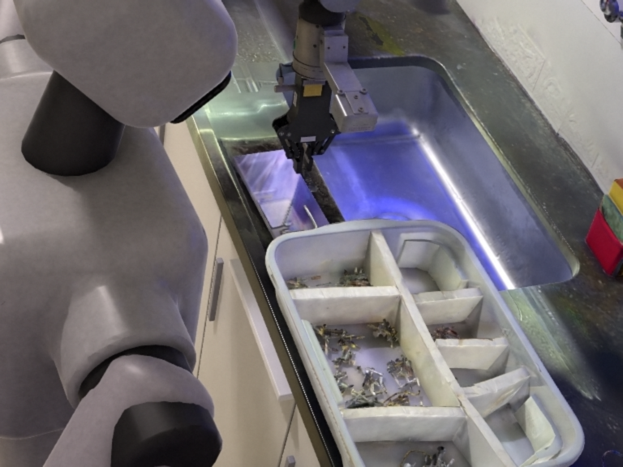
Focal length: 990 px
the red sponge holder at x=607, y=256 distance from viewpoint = 134.4 centimetres
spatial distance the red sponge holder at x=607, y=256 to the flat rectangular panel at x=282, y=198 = 44.8 centimetres
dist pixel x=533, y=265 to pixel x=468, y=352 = 35.4 centimetres
